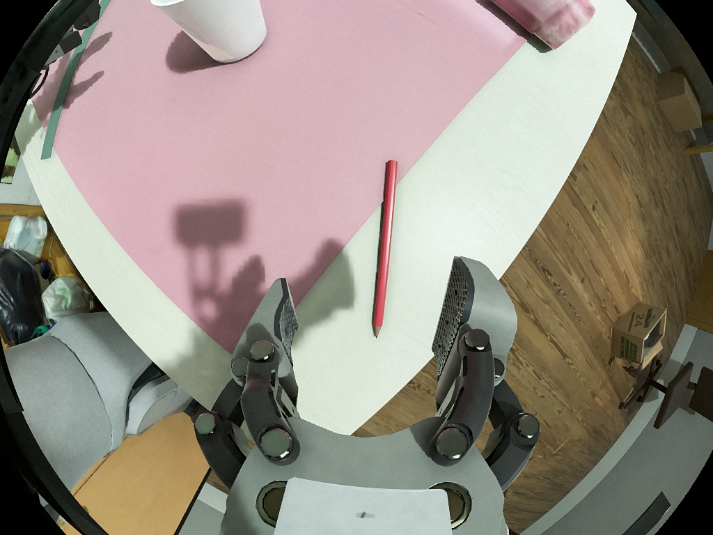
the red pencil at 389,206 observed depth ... 22 cm
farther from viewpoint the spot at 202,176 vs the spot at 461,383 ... The spot at 202,176
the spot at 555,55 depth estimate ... 21 cm
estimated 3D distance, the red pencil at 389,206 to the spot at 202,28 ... 22 cm
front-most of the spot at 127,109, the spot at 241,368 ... The spot at 241,368
